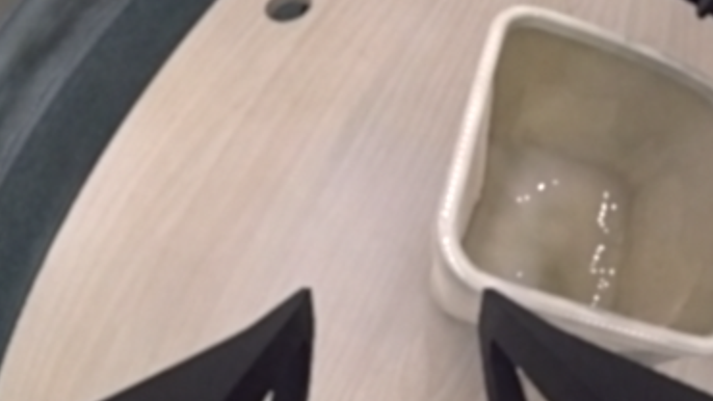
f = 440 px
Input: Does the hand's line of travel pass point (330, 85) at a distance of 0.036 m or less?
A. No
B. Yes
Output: A. No
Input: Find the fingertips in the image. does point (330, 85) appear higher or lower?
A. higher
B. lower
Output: A. higher
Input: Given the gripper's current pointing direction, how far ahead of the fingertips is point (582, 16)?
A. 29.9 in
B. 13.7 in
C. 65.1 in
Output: B. 13.7 in
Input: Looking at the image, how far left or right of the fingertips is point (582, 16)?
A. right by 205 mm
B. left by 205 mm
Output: A. right by 205 mm
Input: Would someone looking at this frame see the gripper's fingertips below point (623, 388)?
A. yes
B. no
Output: B. no
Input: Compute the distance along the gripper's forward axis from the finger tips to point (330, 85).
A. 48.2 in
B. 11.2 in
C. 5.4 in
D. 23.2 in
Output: B. 11.2 in
